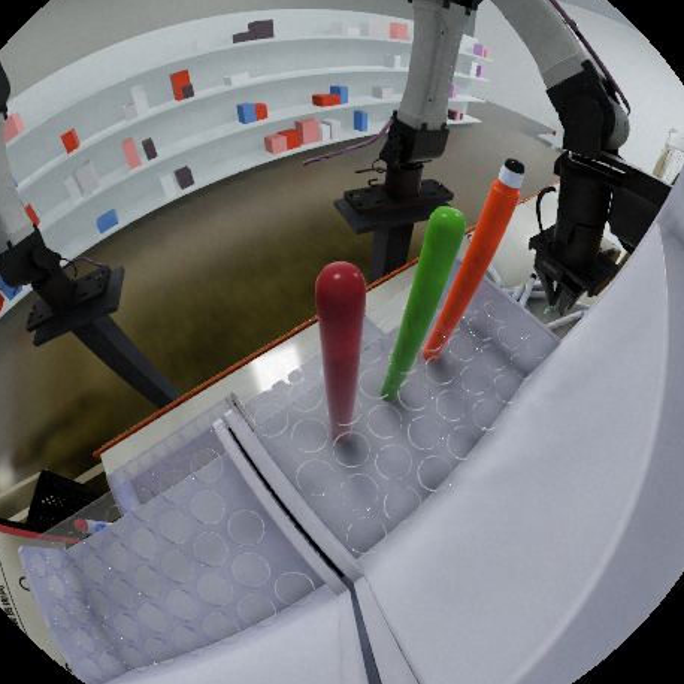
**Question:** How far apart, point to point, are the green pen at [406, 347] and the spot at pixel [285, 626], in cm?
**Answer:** 11.1 centimetres

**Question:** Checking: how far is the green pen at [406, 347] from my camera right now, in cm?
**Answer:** 10.4 centimetres

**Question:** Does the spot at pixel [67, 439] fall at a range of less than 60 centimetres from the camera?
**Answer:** no

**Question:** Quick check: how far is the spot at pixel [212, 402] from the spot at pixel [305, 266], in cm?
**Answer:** 150.0 centimetres

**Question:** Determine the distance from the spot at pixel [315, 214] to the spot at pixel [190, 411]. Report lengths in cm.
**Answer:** 199.1 centimetres

